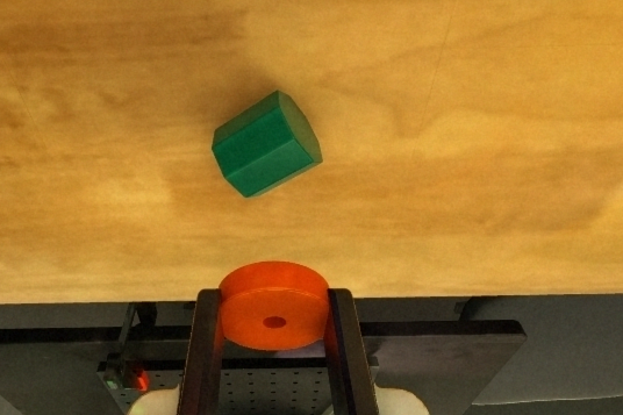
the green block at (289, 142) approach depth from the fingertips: 5.9 centimetres
